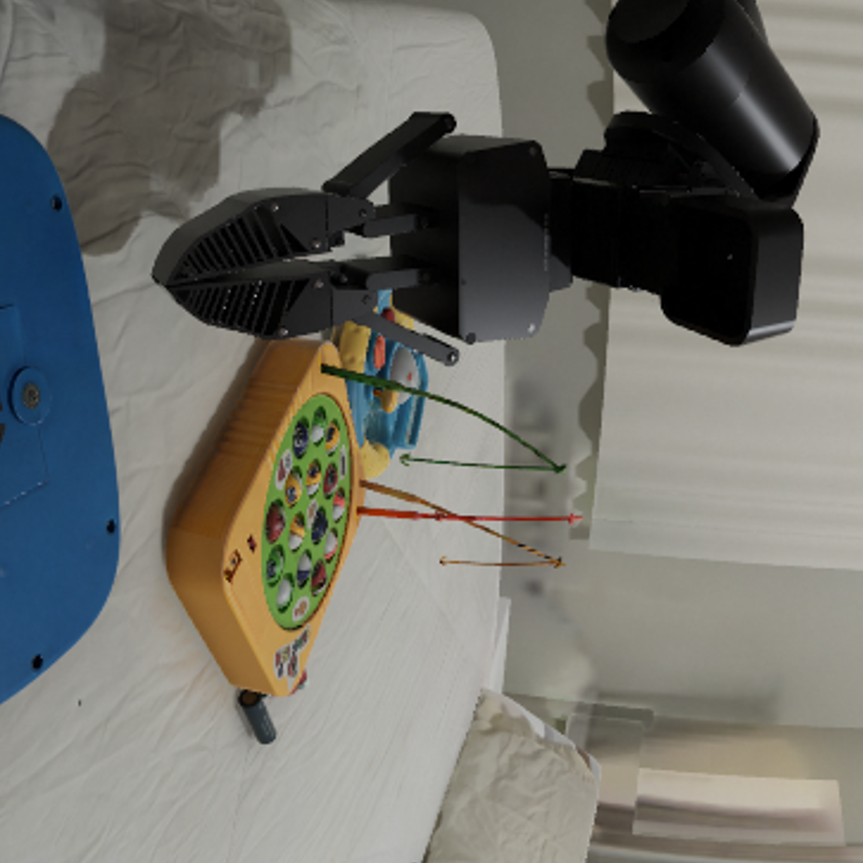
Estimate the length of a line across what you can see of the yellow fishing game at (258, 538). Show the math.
True span ≈ 18.7 cm
Edge pixels: (213, 657), (333, 345)
Span in pixels = √((333 − 213)² + (657 − 345)²) = 334 px
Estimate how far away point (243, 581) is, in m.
0.379
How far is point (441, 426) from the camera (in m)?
0.907
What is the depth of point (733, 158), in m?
0.380
